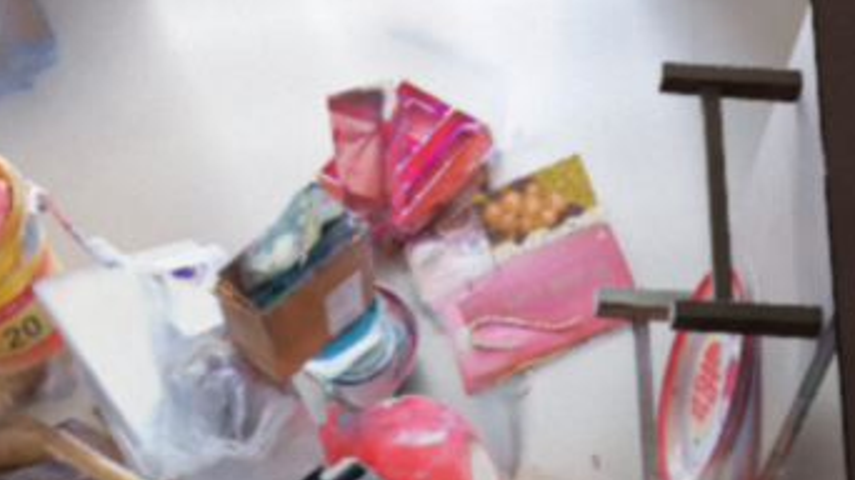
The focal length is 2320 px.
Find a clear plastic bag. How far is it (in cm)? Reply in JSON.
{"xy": [208, 401], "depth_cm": 396.8}
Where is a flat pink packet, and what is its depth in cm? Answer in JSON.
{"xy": [483, 326], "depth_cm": 429.0}
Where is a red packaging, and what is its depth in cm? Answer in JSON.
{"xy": [471, 141], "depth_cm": 441.6}
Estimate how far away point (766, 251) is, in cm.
366.1
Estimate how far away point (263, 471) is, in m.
4.028
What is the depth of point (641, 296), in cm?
399.7
